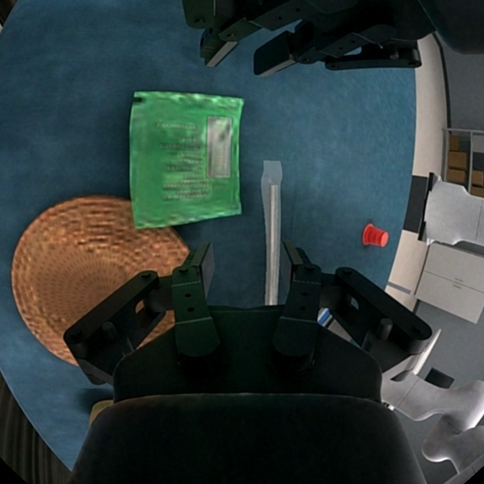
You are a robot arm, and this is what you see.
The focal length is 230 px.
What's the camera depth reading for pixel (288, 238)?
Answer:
0.229 meters
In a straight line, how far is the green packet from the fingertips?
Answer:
0.075 meters
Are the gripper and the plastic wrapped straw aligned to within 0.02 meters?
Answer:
No
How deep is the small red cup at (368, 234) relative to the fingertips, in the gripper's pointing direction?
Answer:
0.139 meters
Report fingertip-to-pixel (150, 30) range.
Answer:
0.186 meters
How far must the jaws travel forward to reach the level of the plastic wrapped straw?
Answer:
0.065 meters
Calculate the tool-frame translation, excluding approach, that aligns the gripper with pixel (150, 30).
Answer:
Left by 0.073 meters, then up by 0.170 meters
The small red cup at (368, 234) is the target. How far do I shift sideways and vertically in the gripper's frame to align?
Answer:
Right by 0.170 meters, then down by 0.035 meters
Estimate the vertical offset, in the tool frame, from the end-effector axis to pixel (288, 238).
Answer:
Down by 0.016 meters
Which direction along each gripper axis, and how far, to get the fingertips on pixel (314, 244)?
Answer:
Right by 0.076 meters, then down by 0.031 meters, then forward by 0.094 meters
